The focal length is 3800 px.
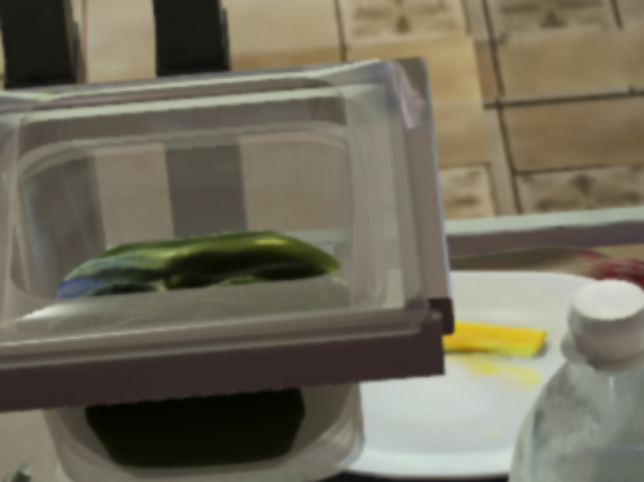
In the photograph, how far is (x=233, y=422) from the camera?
54.82 inches

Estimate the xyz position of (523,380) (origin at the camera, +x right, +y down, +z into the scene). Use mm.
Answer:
(108, 75, 2035)

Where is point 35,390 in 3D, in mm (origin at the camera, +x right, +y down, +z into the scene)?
(-102, 53, 1353)

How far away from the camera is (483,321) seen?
2086mm

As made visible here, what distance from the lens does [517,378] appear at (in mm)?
2037

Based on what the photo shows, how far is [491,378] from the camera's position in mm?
2038

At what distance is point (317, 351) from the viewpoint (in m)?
1.349

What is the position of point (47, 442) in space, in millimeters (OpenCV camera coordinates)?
(-146, 108, 2028)

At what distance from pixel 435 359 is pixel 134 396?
0.354 ft

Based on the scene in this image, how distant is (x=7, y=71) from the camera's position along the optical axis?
7.688ft

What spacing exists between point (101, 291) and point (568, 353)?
7.39 inches

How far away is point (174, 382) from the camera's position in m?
1.353

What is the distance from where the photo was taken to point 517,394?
2024 mm

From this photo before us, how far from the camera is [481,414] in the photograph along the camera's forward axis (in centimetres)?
200.9
